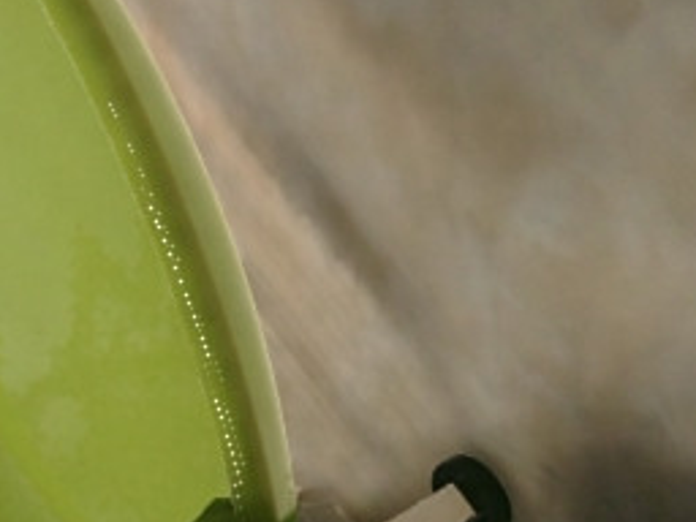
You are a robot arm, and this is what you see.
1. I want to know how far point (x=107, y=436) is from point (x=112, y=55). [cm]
8.2 cm
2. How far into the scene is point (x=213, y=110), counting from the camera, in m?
0.348 m
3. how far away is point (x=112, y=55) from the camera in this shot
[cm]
9.8 cm
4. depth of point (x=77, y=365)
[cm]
16.6 cm
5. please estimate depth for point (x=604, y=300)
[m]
0.250 m
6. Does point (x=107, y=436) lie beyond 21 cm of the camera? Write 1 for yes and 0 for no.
0
